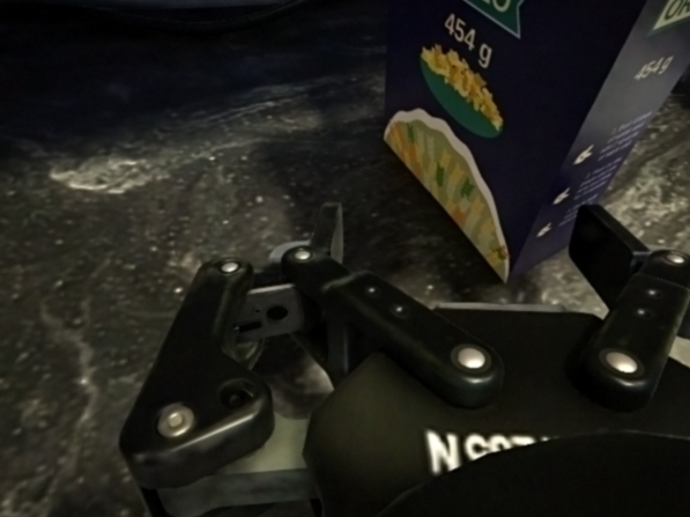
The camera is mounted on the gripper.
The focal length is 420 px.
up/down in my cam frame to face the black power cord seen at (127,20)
up
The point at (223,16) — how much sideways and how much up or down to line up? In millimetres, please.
left: 149, then up: 67
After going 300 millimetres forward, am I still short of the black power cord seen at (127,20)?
no
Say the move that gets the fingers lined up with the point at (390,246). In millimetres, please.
left: 24, then down: 27
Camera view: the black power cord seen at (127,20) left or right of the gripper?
left
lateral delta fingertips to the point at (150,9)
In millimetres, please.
left: 208
